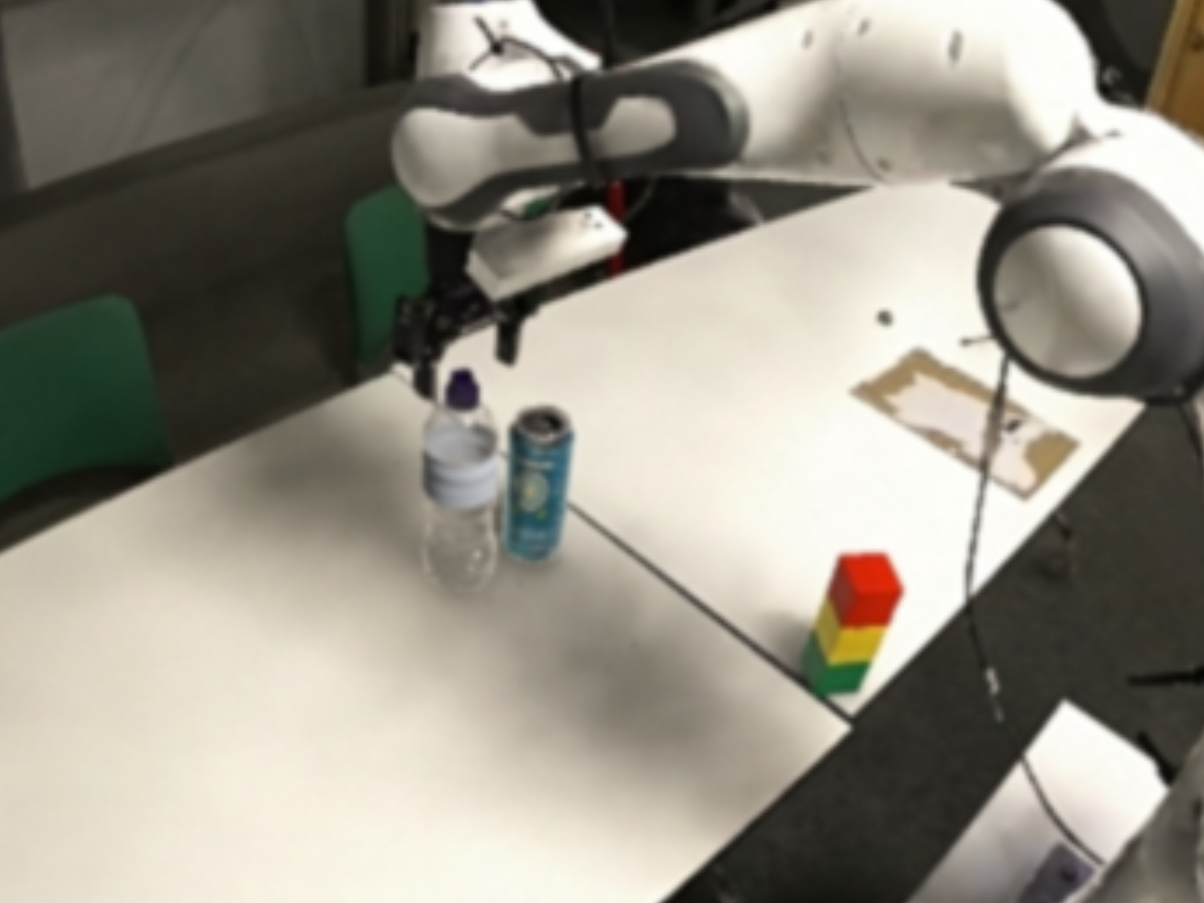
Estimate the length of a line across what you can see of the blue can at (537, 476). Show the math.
Actual size ≈ 16.4 cm
Opposite edges: (532, 559), (543, 406)
Apparent size = √((543 − 532)² + (559 − 406)²) = 153 px
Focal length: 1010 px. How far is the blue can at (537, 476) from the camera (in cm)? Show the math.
Depth = focal length × actual size / apparent size = 1010 × 16.4 / 153 = 108.3 cm
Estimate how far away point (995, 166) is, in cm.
44.1
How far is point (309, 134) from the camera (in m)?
2.164
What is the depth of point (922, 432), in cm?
132.2
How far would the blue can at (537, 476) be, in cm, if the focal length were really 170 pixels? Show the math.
Depth = focal length × actual size / apparent size = 170 × 16.4 / 153 = 18.2 cm
